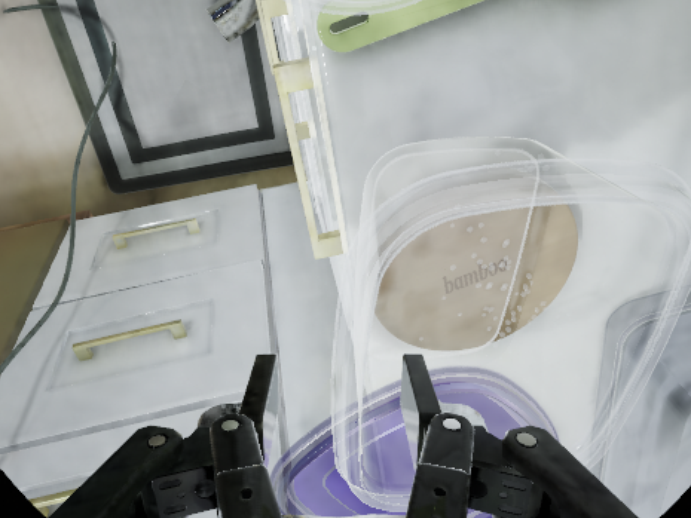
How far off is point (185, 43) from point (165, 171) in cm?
27.3

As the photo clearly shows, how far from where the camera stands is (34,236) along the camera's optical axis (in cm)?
103.4

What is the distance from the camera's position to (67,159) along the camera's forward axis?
1.118 m

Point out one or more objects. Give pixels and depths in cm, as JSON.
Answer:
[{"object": "drawer", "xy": [211, 236], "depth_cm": 95.2}]

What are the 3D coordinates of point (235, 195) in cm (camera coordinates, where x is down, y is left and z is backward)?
(-12.5, 21.5, -105.5)

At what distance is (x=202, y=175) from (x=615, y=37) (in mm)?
1061

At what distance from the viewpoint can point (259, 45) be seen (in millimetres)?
1048

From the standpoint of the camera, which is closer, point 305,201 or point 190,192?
point 305,201

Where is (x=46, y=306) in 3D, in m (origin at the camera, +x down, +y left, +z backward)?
(0.075, 0.472, -0.846)

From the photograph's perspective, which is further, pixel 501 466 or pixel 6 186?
pixel 6 186

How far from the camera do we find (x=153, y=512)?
0.453 feet

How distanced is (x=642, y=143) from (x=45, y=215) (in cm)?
123.0

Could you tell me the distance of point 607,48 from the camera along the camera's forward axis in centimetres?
21.2

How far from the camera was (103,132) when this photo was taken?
108.9 centimetres

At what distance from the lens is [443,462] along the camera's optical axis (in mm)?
131

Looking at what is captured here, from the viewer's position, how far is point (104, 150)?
3.644 ft

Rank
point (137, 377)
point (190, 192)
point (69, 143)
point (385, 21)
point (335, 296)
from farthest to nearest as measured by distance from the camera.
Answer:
point (190, 192) → point (69, 143) → point (335, 296) → point (137, 377) → point (385, 21)

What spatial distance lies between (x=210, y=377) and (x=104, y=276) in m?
0.339
